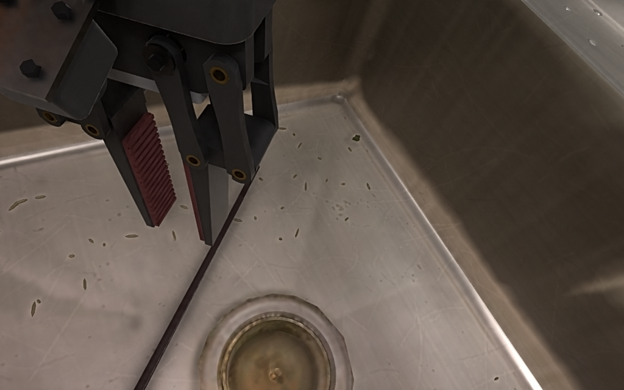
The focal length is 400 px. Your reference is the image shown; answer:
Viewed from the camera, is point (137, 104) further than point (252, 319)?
No

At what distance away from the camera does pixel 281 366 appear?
0.314 m

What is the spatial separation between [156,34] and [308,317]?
0.810 feet

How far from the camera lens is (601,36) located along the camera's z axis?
0.865 ft

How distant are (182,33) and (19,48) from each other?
3.8cm

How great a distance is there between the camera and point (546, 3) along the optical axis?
0.270m

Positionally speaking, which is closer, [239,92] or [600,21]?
[239,92]

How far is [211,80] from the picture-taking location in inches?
4.90

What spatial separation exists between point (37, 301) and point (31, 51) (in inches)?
9.29

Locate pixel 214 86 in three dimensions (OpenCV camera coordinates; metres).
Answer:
(-0.031, -0.034, 0.126)

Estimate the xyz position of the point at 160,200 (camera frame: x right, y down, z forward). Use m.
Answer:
(-0.084, 0.003, 0.222)

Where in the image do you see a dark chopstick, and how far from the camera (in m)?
(203, 267), 0.302 m

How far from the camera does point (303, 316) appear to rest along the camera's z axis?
0.319m

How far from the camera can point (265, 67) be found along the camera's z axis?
0.495 feet

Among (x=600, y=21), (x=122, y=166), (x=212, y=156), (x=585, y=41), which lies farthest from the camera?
(x=600, y=21)

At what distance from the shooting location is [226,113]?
5.27 inches

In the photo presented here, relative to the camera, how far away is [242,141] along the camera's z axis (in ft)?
0.467

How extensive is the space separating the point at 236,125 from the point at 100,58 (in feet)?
0.148
